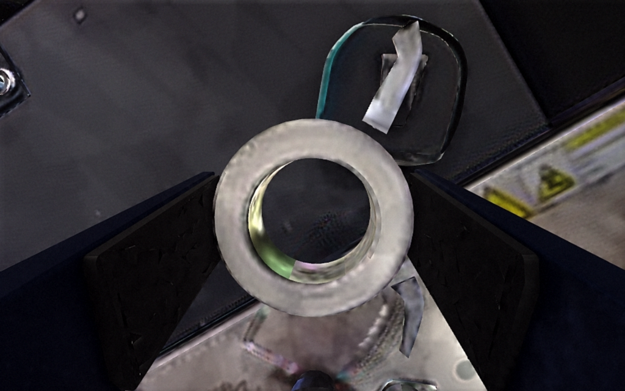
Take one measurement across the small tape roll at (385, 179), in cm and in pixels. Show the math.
Real size ≈ 5.6 cm
Edges: (211, 217), (413, 217)
Apparent size = 413 - 211 = 202 px
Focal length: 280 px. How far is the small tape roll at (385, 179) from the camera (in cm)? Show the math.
Distance = focal length * real size / apparent size = 280 * 5.6 / 202 = 7.8 cm
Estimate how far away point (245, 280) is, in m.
0.080
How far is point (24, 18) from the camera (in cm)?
19.2
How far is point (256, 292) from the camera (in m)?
0.080
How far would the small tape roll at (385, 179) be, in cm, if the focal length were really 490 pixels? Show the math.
Distance = focal length * real size / apparent size = 490 * 5.6 / 202 = 13.6 cm
